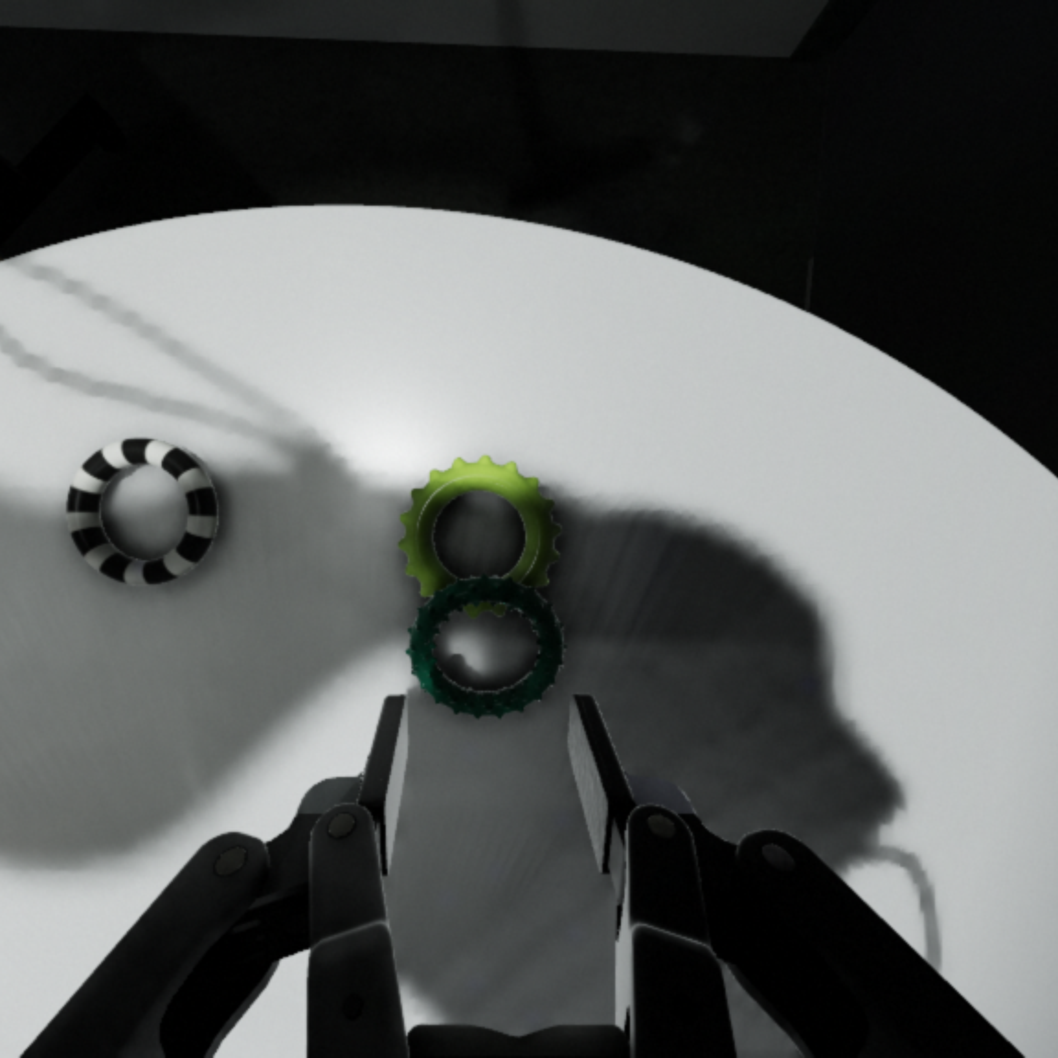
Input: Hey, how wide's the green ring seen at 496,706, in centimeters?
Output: 5.9 centimeters
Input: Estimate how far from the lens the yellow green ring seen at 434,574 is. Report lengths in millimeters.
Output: 175 millimeters
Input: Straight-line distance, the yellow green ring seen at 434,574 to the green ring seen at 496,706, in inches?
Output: 2.3 inches
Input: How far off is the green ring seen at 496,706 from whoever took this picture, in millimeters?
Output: 178 millimeters
